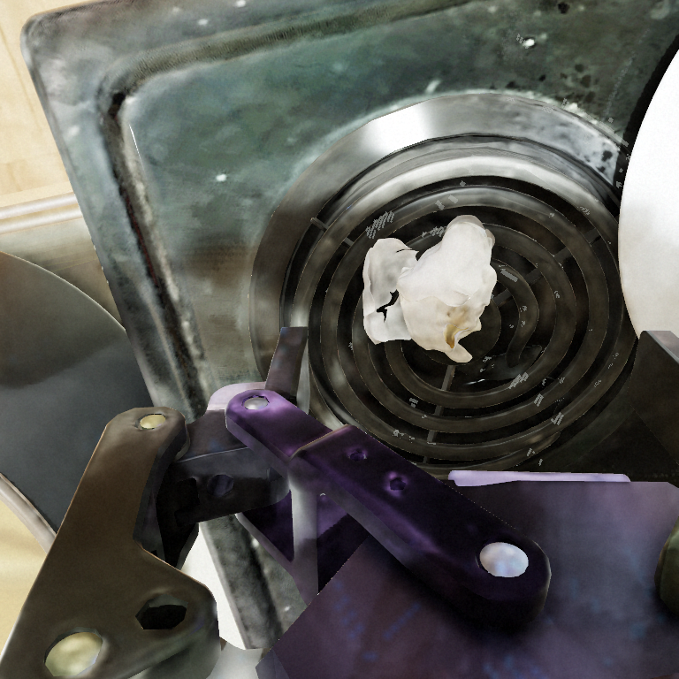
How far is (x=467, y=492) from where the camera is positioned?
0.316ft

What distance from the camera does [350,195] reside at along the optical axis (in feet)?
0.813

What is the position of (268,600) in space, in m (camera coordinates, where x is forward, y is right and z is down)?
(0.329, -0.039, 0.143)

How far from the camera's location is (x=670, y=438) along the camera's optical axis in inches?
5.53

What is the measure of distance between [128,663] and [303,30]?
0.211 meters

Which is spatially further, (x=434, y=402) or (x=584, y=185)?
(x=434, y=402)

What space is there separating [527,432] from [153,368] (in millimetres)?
173

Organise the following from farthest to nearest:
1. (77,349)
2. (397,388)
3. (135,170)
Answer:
(397,388) → (77,349) → (135,170)

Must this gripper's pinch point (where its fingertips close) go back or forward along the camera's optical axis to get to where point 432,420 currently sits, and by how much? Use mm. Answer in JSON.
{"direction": "forward", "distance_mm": 103}

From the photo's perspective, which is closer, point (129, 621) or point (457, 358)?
point (129, 621)

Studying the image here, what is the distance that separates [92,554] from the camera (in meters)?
0.080

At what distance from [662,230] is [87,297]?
0.260 metres

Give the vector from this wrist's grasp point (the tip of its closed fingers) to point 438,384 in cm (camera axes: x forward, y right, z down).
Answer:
(13.8, 1.6, 2.3)

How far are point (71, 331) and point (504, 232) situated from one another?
0.192 meters

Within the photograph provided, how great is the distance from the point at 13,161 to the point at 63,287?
1016mm

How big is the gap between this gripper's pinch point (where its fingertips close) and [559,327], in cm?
10.2

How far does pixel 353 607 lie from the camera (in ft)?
0.249

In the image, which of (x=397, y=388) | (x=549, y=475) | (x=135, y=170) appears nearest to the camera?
(x=549, y=475)

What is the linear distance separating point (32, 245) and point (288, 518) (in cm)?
24.7

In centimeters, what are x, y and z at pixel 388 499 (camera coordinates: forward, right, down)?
(8.4, 0.7, 2.2)

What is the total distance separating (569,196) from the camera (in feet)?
0.762

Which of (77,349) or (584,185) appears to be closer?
(584,185)

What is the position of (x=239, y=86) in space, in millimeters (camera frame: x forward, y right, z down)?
(229, -38, -96)

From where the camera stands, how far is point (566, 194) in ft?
0.761

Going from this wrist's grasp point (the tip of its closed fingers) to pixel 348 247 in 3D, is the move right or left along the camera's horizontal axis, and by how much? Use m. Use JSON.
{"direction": "left", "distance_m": 0.031}

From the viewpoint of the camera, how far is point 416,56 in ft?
0.735

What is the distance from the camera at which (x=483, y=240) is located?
0.215 meters
